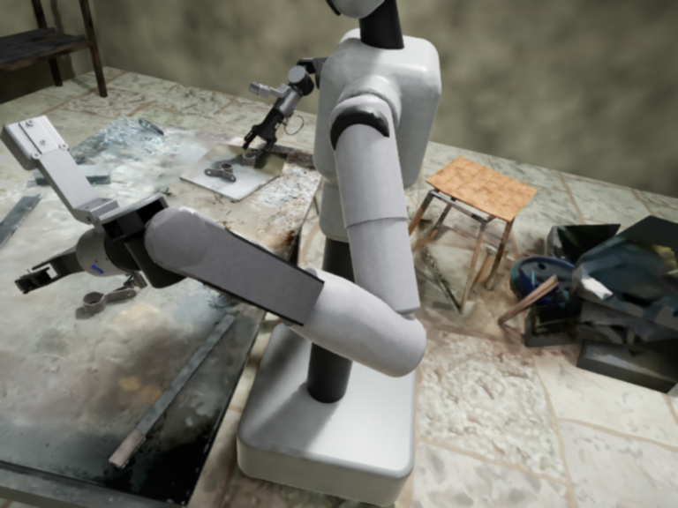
Which lies at a shorter distance from the camera: the stool seen at [497, 203] or point [354, 241]?
Answer:
Point [354, 241] is the nearer one.
Using depth, how far is the stool seen at [497, 203] from the grey flat steel bar seen at [157, 408]?
Answer:
169 cm
What's the depth of the grey flat steel bar seen at [157, 408] in this frame?
Answer:
Approximately 69 cm.
